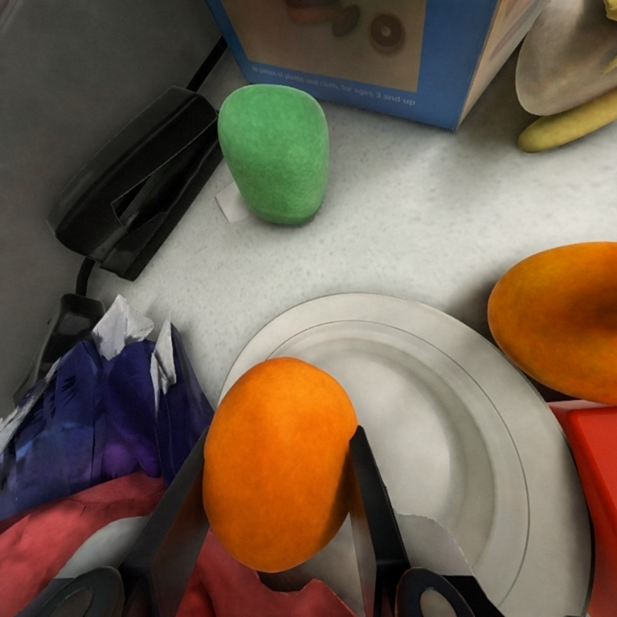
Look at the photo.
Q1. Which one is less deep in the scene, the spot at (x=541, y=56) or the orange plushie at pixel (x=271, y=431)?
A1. The orange plushie at pixel (x=271, y=431)

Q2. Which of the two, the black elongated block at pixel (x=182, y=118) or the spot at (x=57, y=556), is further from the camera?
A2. The black elongated block at pixel (x=182, y=118)

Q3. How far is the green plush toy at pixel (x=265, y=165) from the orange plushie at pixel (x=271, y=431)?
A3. 11.4cm

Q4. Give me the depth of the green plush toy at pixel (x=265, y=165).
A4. 10.3cm

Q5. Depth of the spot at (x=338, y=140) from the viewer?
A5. 15.2cm

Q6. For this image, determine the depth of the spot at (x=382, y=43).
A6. 11.1cm

